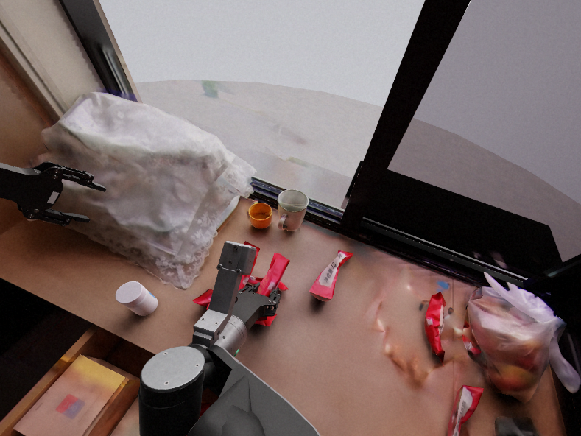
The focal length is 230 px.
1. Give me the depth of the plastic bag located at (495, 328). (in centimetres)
That's 43.2 cm.
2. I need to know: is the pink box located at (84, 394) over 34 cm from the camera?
Yes
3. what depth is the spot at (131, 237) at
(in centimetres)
About 59.3 cm.
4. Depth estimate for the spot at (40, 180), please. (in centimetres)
Close to 38.4 cm.
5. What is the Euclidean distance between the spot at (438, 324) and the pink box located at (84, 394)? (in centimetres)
It comes to 76.9 cm.
